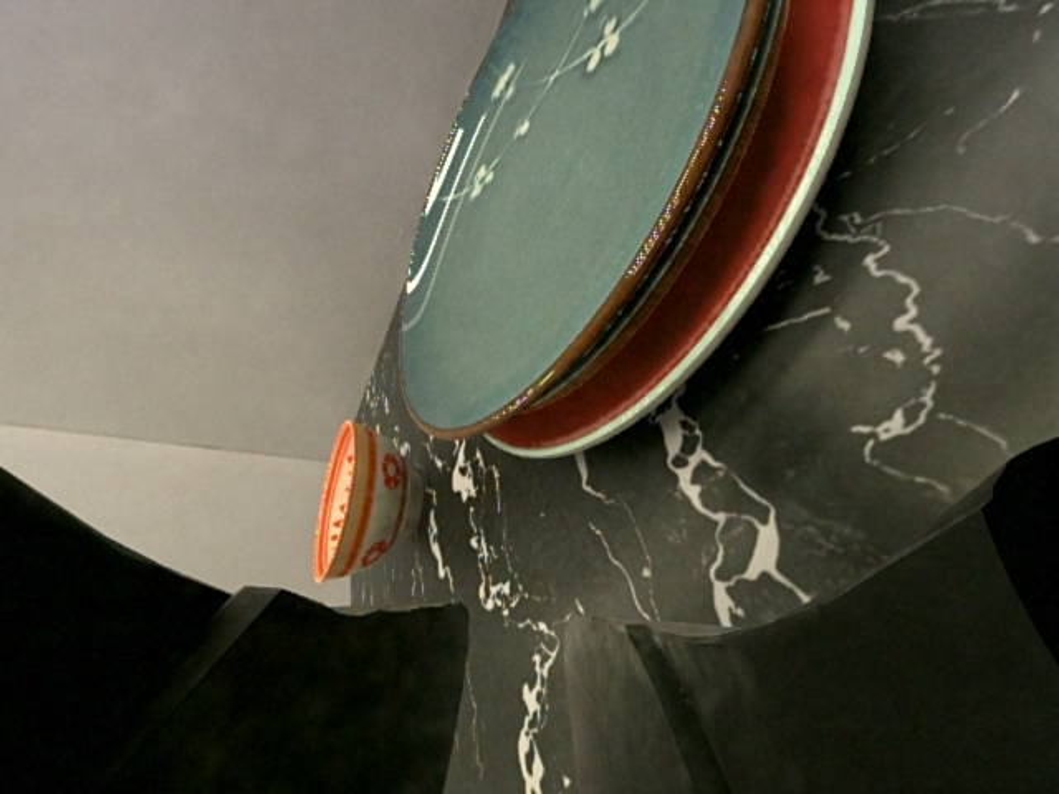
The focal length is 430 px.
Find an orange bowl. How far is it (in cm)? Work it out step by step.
Location: (368, 520)
Endpoints: (358, 572), (385, 437)
Apparent size = sqrt((385 - 358)^2 + (572 - 437)^2) = 138 px
True size: about 9.2 cm
Distance from the camera = focal length * true size / apparent size = 430 * 9.2 / 138 = 28.7 cm
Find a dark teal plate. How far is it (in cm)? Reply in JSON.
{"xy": [523, 242], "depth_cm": 18.0}
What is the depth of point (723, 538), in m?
0.121
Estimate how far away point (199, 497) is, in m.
0.526
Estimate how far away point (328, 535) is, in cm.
34.1
